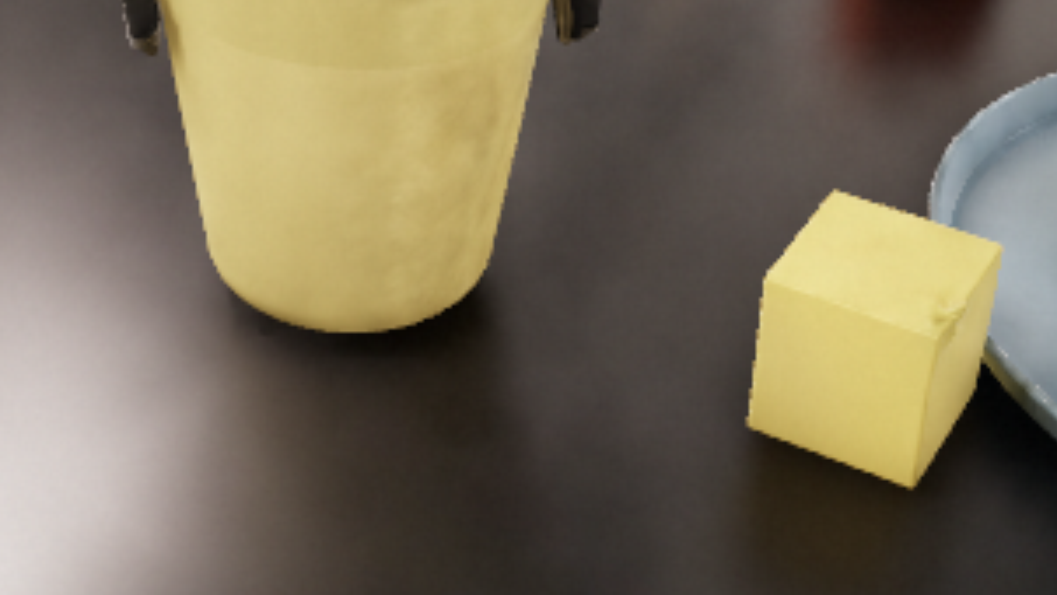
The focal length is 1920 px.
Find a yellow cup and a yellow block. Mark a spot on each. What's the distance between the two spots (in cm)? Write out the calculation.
Yellow cup: pixel (355, 183), depth ≈ 34.2 cm
Yellow block: pixel (901, 309), depth ≈ 33.4 cm
Offset in the image plane ≈ 9.8 cm
Depth offset = 34.2 − 33.4 = 0.8 cm
Distance = √(offset in the image plane² + depth offset²) = √(9.8² + 0.8²) = 9.8 cm
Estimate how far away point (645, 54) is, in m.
0.472
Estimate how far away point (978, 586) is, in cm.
33.0
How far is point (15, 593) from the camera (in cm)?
31.5
